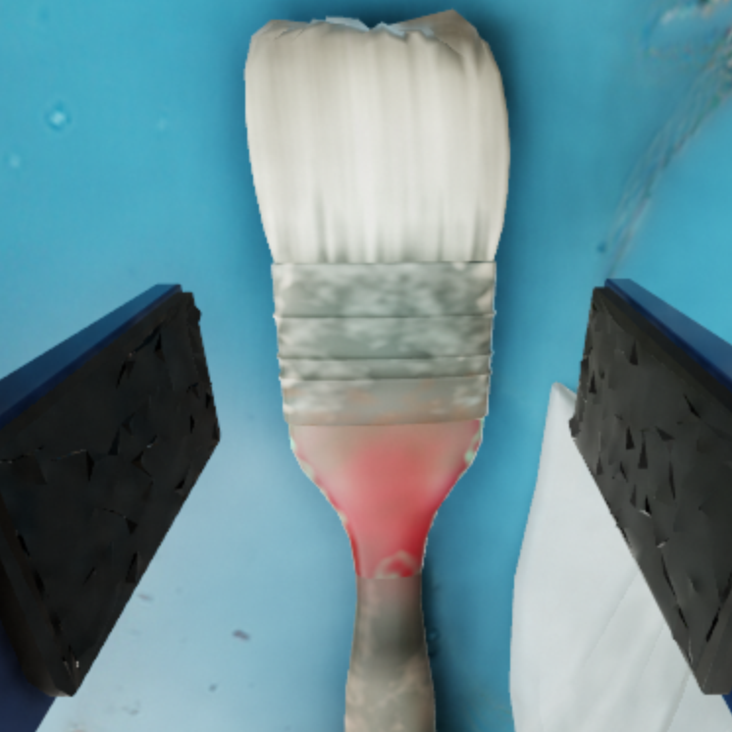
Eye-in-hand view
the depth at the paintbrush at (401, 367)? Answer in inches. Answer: about 4.4 inches
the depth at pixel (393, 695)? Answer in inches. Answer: about 5.2 inches
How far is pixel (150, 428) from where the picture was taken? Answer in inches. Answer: about 2.8 inches
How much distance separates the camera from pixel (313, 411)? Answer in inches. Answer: about 4.5 inches
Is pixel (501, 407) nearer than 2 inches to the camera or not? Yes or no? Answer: no
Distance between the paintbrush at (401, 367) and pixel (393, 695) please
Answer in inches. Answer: about 3.4 inches
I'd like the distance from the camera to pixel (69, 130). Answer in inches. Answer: about 4.6 inches
